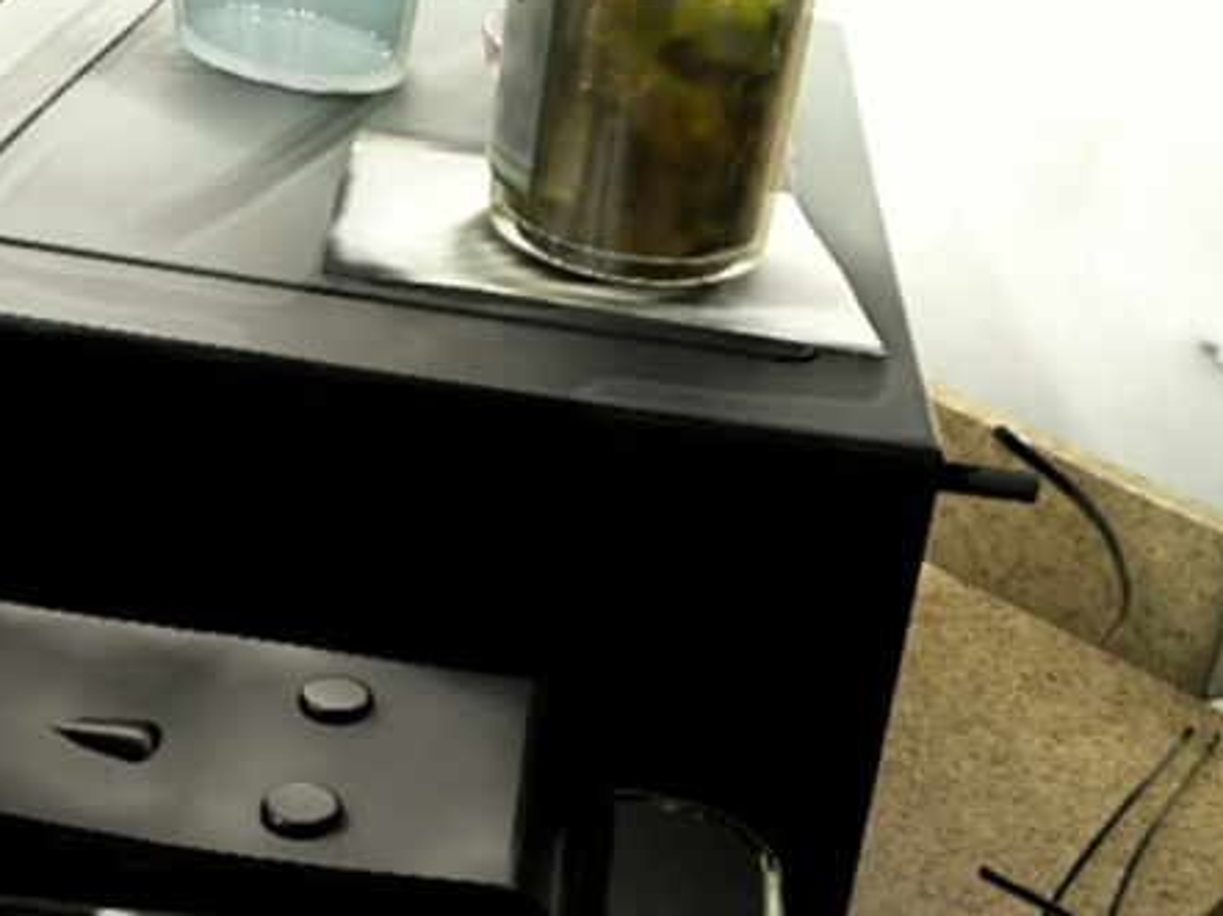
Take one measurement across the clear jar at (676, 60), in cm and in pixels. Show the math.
Actual span ≈ 9.3 cm
Endpoints: (501, 40), (801, 75)
Apparent span = sqrt((801 - 501)^2 + (75 - 40)^2) = 302 px
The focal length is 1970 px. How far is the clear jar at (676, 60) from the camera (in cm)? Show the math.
Depth = focal length * actual span / apparent span = 1970 * 9.3 / 302 = 60.7 cm
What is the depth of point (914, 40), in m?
1.044
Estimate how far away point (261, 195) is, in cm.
63.9
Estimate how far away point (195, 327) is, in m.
0.548
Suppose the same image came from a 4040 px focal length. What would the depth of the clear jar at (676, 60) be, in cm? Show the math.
Depth = focal length * actual span / apparent span = 4040 * 9.3 / 302 = 124.4 cm
